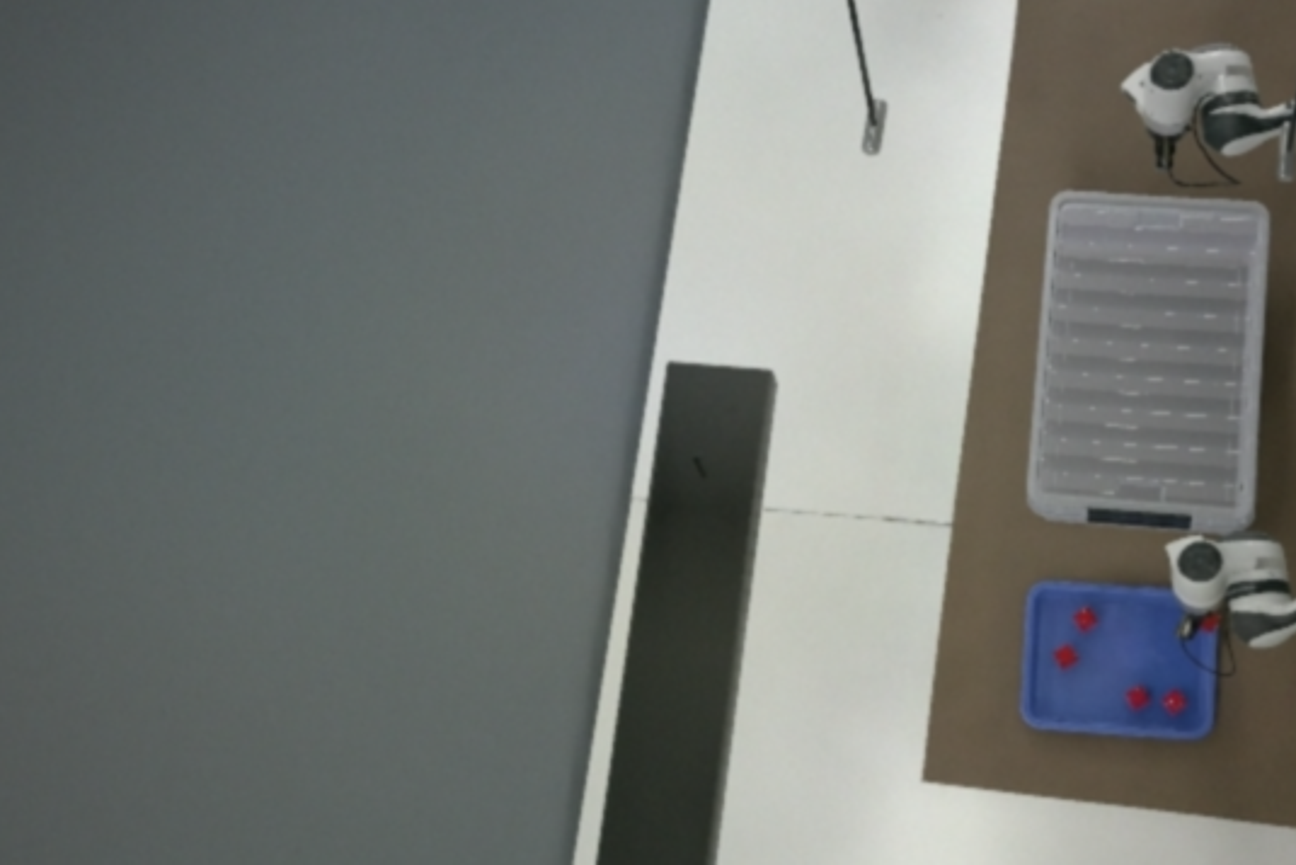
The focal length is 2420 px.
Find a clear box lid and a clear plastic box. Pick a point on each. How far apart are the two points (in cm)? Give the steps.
Clear box lid: at (1178, 386), depth ≈ 426.9 cm
Clear plastic box: at (1166, 522), depth ≈ 419.0 cm
Gap in the image plane ≈ 23.8 cm
Depth gap = 426.9 − 419.0 = 7.9 cm
Distance = √(gap in the image plane² + depth gap²) = √(23.8² + 7.9²) = 25.1 cm
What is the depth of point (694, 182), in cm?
471.8
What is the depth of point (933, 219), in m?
4.617
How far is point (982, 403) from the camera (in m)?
4.486
